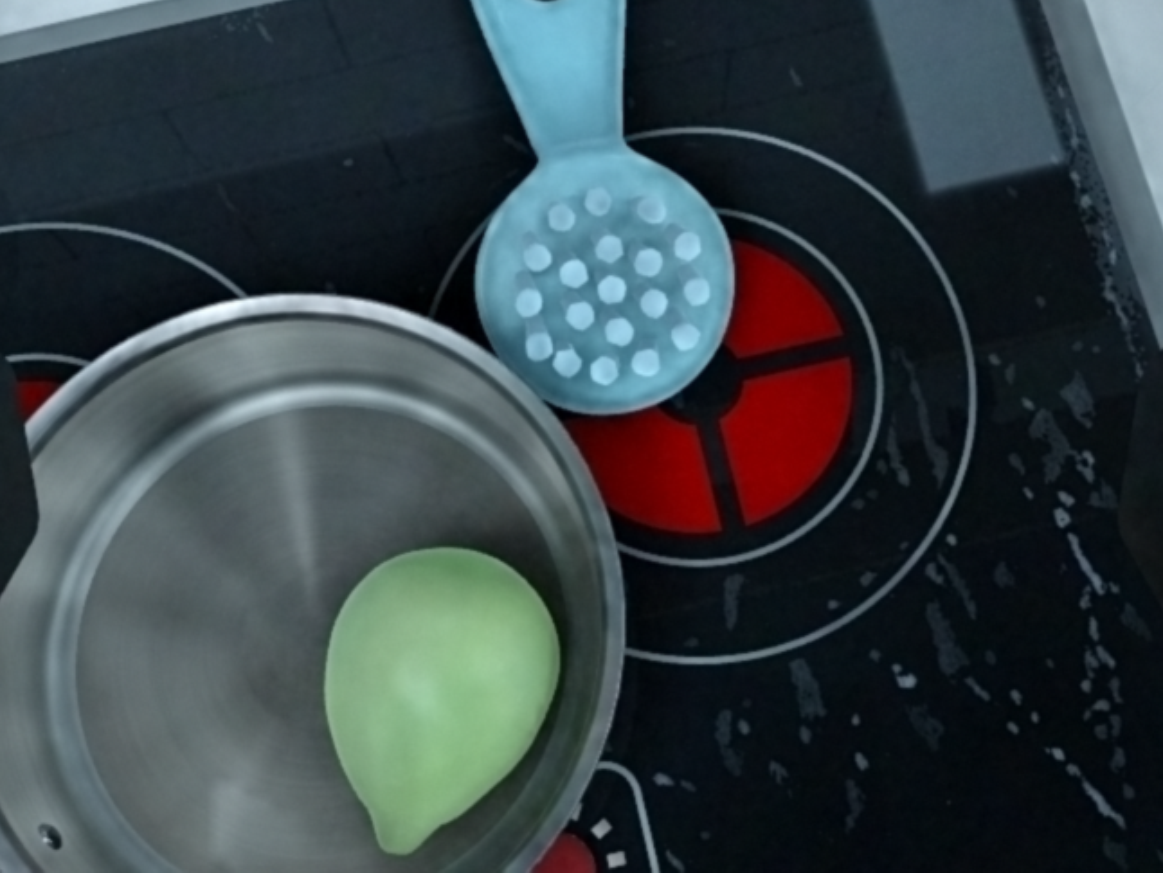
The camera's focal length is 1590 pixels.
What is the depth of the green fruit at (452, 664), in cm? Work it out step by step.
Actual size ≈ 3.6 cm
Opposite edges: (336, 753), (539, 598)
Size in pixels = sqrt((539 - 336)^2 + (753 - 598)^2) = 255 px
Depth = focal length * actual size / size in pixels = 1590 * 3.6 / 255 = 22.4 cm
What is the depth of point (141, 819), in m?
0.245
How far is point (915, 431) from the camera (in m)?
0.257
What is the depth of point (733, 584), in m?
0.252
